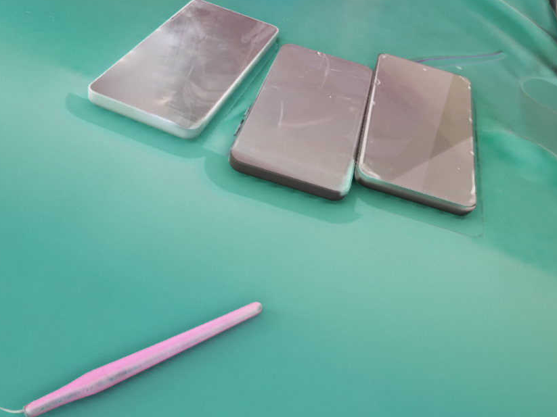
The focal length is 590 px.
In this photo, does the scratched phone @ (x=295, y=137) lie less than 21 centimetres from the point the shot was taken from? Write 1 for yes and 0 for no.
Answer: 0
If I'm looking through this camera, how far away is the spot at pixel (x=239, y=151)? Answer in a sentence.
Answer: Measured from the camera, the spot at pixel (x=239, y=151) is 35.2 centimetres away.
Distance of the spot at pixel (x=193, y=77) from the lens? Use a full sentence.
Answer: The distance between the camera and the spot at pixel (x=193, y=77) comes out to 39.8 centimetres.
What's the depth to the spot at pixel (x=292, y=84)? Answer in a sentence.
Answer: From where the picture was taken, the spot at pixel (x=292, y=84) is about 41.6 centimetres away.
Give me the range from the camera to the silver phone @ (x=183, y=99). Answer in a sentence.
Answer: In this image, the depth of the silver phone @ (x=183, y=99) is roughly 37.8 centimetres.
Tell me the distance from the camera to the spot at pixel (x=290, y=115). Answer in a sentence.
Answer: From the viewpoint of this photo, the spot at pixel (x=290, y=115) is 38.8 centimetres away.
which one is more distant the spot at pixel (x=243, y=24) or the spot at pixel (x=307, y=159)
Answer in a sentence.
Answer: Comparing how far the spot at pixel (x=243, y=24) and the spot at pixel (x=307, y=159) are from the camera, the farther is the spot at pixel (x=243, y=24).
